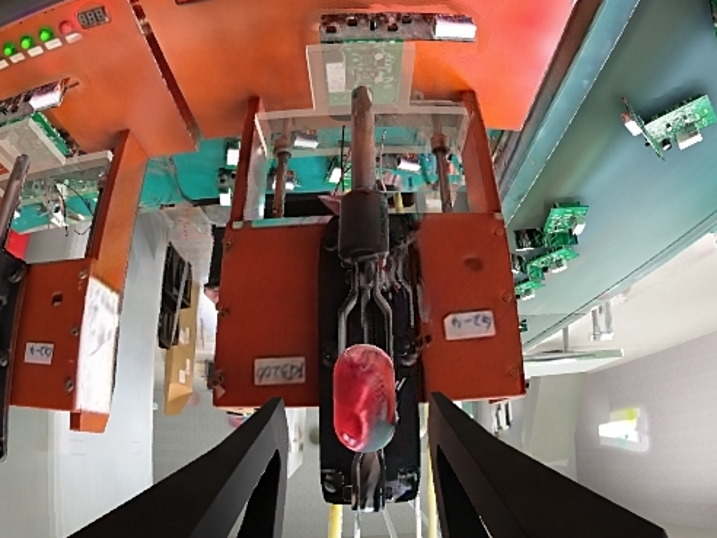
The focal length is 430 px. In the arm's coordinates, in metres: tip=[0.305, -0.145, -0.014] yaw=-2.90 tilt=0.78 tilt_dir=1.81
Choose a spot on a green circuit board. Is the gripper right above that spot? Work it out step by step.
Green circuit board: pixel (372, 24)
Spot straight below the gripper: (355, 355)
Error right in the image ≈ 0.015 m
Error up in the image ≈ -0.051 m (as if seen from straight overhead; perspective puts the point's pixel above the landing spot)
Image right, in the arm's axes = (cos(yaw), sin(yaw)) = (cos(-2.90), sin(-2.90)) = (-0.971, -0.239)
Image up, in the arm's axes = (-sin(yaw), cos(yaw)) = (0.239, -0.971)
Move = error right · image right + error up · image up = 0.015 · (-0.971, -0.239) + (-0.051) · (0.239, -0.971) = (-0.027, 0.046) m
Goal = tip + move = (0.305, -0.145) + (-0.027, 0.046) = (0.278, -0.099) m
Distance to move = √((-0.027)² + 0.046²) = 0.053 m
Lined up (within 0.02 m)? 0.053 ≥ 0.02, so no
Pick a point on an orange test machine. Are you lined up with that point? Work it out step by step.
Orange test machine: pixel (213, 2)
Spot straight below the gripper: (355, 355)
Error right in the image ≈ -0.090 m
Error up in the image ≈ -0.035 m (as if seen from straight overhead; perspective puts the point's pixel above the landing spot)
Image right, in the arm's axes = (cos(yaw), sin(yaw)) = (cos(-2.90), sin(-2.90)) = (-0.971, -0.239)
Image up, in the arm's axes = (-sin(yaw), cos(yaw)) = (0.239, -0.971)
Move = error right · image right + error up · image up = -0.090 · (-0.971, -0.239) + (-0.035) · (0.239, -0.971) = (0.079, 0.055) m
Goal = tip + move = (0.305, -0.145) + (0.079, 0.055) = (0.384, -0.090) m
Distance to move = √(0.079² + 0.055²) = 0.096 m
Lined up (within 0.02 m)? 0.096 ≥ 0.02, so no
